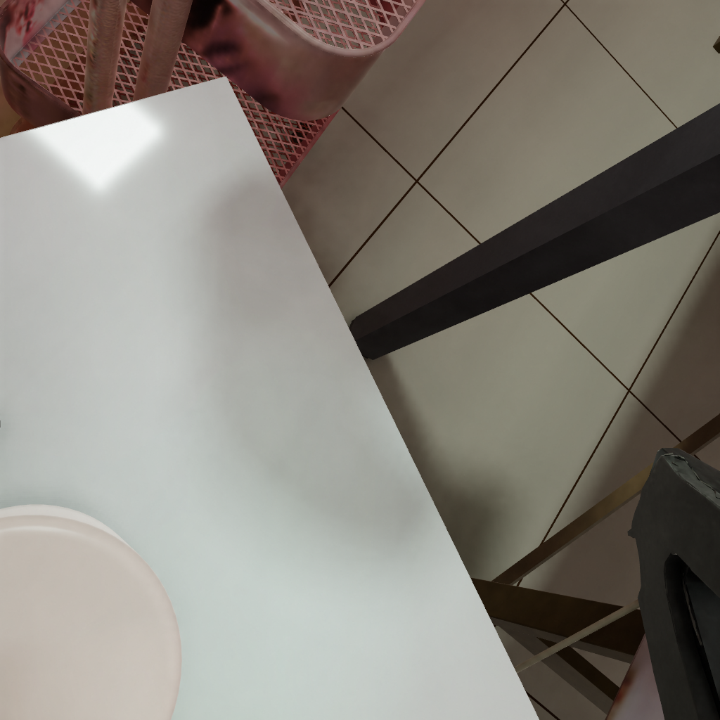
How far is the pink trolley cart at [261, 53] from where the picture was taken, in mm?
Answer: 465 millimetres
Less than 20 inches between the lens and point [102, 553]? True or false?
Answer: True
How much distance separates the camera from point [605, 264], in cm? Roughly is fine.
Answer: 152 centimetres
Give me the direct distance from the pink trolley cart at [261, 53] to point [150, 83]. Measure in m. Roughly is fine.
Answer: 0.11 metres
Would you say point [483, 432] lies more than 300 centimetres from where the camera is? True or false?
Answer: False
